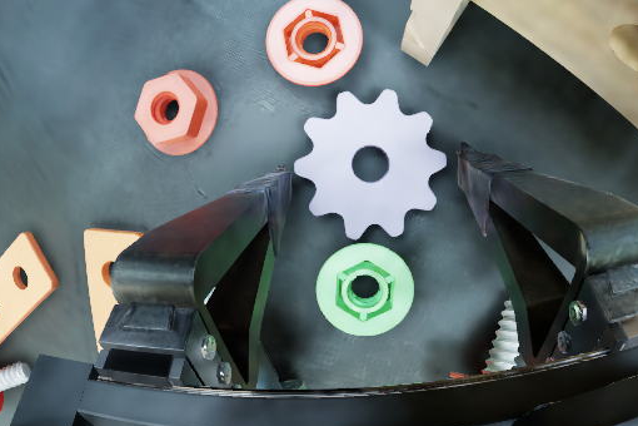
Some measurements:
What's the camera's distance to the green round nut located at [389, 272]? 14.1 cm
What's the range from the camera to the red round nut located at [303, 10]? 14.3 cm
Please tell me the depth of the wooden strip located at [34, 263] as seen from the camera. 15.2 cm
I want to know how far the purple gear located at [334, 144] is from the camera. 14.6 cm
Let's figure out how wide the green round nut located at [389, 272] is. 3.4 cm
